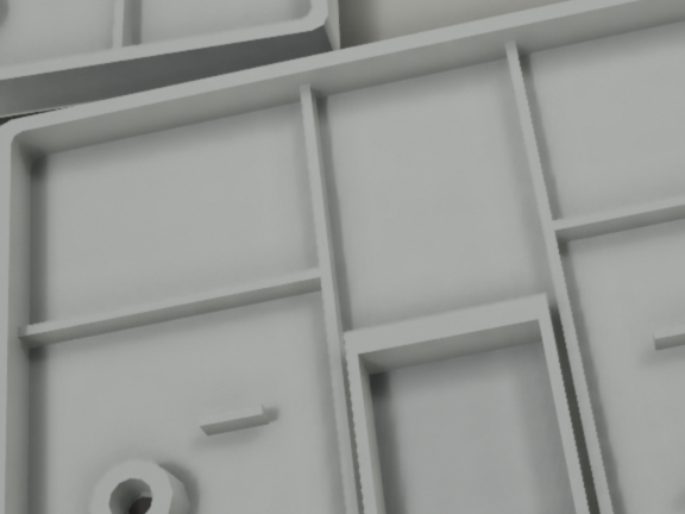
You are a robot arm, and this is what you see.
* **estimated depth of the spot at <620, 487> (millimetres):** 124
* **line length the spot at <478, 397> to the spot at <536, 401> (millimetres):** 5
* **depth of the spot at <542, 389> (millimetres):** 130
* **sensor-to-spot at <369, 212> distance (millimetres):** 143
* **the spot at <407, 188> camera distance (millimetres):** 143
